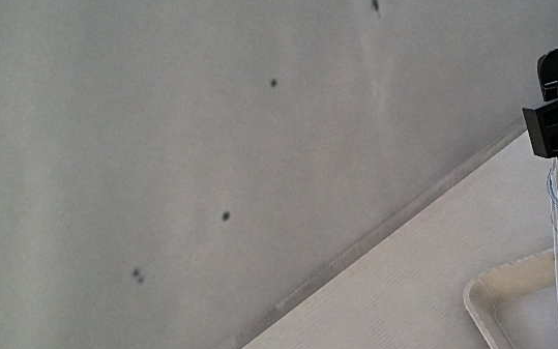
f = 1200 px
> From the camera's point of view, is point (504, 169) more than 38 centimeters away?
yes
> Would point (375, 257) be more than 100 centimeters from the camera in this shot?
no
> Point (550, 151) and point (538, 162): which is further from the camera? Reply in plain English.
My answer is point (538, 162).
> Guess how far point (429, 287) is from the lens. Reply in plain English.
I'd estimate 81.1 centimeters.
> camera to point (363, 316) distance pls
Reply in plain English.
80.1 centimeters or so.
